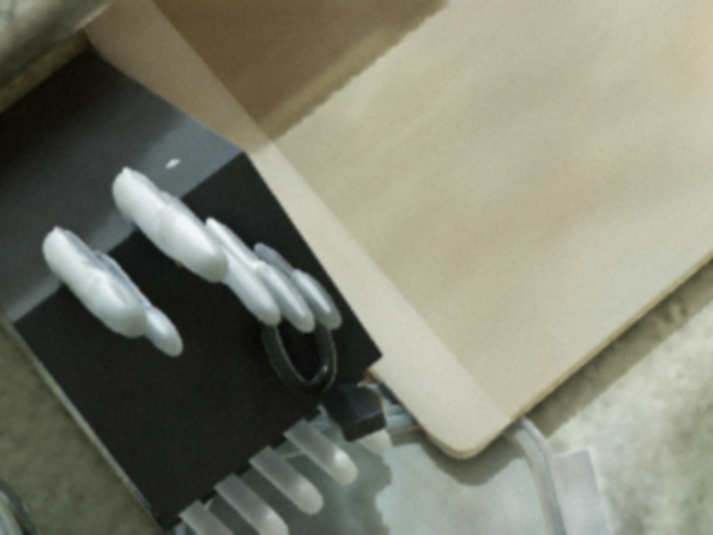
Comparing the small knife at (311, 446) with point (164, 339), the nearer to the camera is point (164, 339).
The camera sees point (524, 80) at a depth of 1.32 m.
Along the camera's viewing axis, point (292, 216) is 1.31 m out.
Point (563, 260) is at a depth of 1.30 m.
Measured point to point, point (309, 365) and the small knife at (311, 446) are 0.05 m apart.
